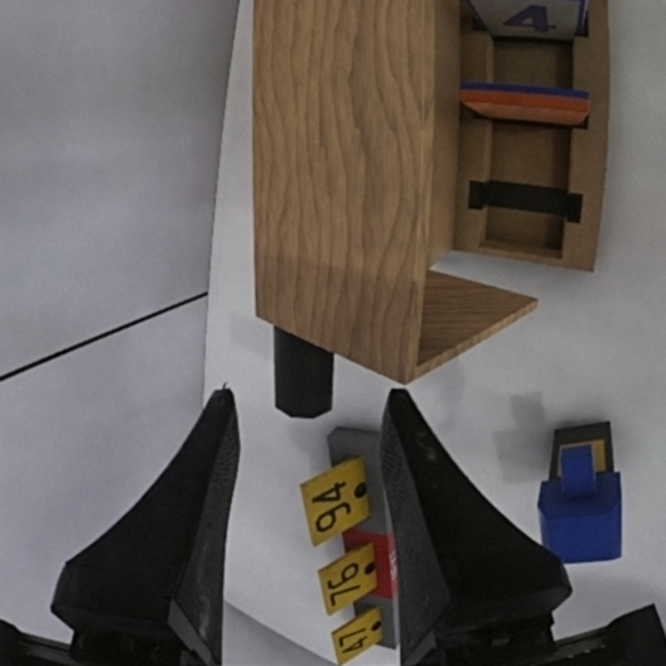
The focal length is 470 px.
The yellow number plate at pixel (x=333, y=580) is how far from the camera?
(A) 0.227 metres
(B) 0.330 metres
(C) 0.108 metres
(D) 0.157 metres
B

Which of the point at (x=326, y=347) and the blue boxy block at pixel (x=589, y=527) is at the greater distance from the camera?
(A) the blue boxy block at pixel (x=589, y=527)
(B) the point at (x=326, y=347)
A

Say which is more distant from the camera: the point at (x=401, y=478) or the point at (x=559, y=278).
(A) the point at (x=559, y=278)
(B) the point at (x=401, y=478)
A

Tell me the distance from the viewpoint to the point at (x=613, y=423).
(A) 1.800 metres
(B) 0.478 metres
(C) 0.928 metres
(D) 0.247 metres
D

Between the point at (x=33, y=609) and the point at (x=4, y=459), which is at greater depth?
(A) the point at (x=33, y=609)
(B) the point at (x=4, y=459)
A

What's the 3D distance the yellow number plate at pixel (x=333, y=580) to the blue boxy block at pixel (x=589, y=527)?
(A) 0.389 metres
(B) 0.210 metres
B

